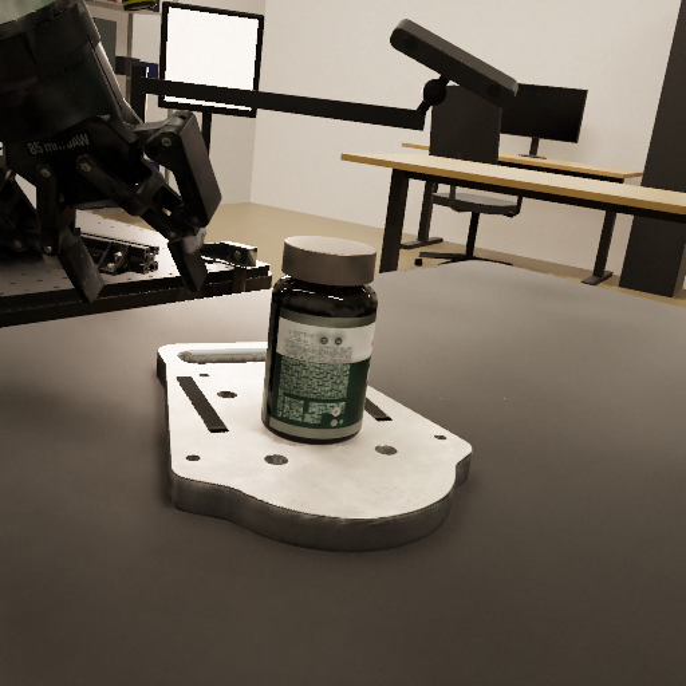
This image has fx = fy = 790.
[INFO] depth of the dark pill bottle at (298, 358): 45 cm.
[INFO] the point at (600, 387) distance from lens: 71 cm.
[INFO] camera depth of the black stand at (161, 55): 171 cm.
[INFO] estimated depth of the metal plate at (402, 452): 48 cm.
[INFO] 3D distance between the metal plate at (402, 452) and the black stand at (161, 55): 148 cm.
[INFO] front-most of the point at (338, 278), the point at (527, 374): The point at (338, 278).
